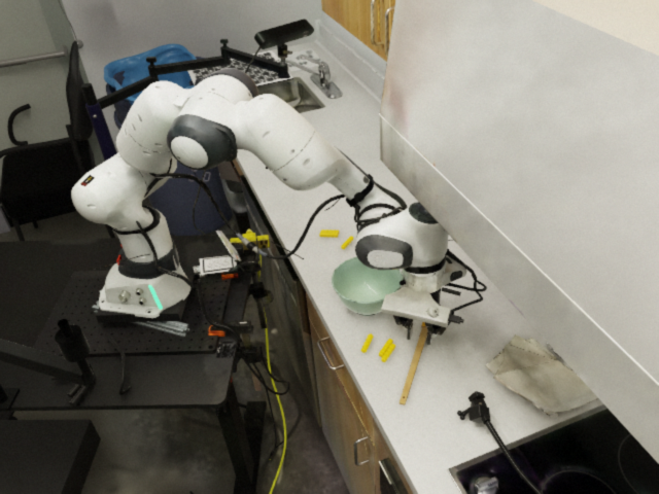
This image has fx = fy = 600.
Of point x=577, y=67 and the beige folded cloth seen at x=549, y=374, the more remote from the camera is the beige folded cloth seen at x=549, y=374.
The cupboard door seen at x=346, y=443 appears at a camera distance of 1731 millimetres.
Relative to the camera, point x=599, y=129 sits at a depth of 503 millimetres.
